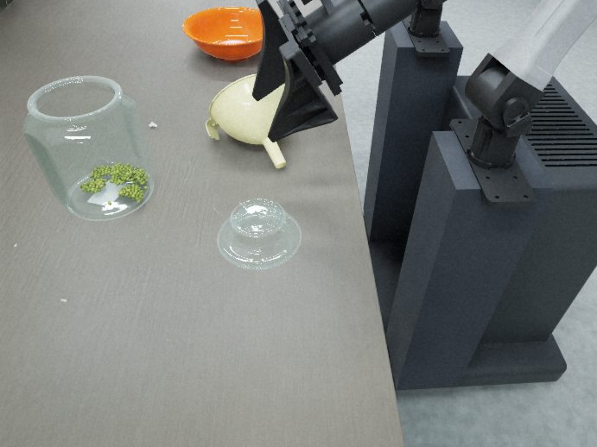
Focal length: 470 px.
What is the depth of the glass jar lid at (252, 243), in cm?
50.8
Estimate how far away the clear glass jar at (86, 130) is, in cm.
52.6
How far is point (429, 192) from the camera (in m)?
0.763
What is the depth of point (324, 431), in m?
0.396
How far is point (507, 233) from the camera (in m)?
0.711
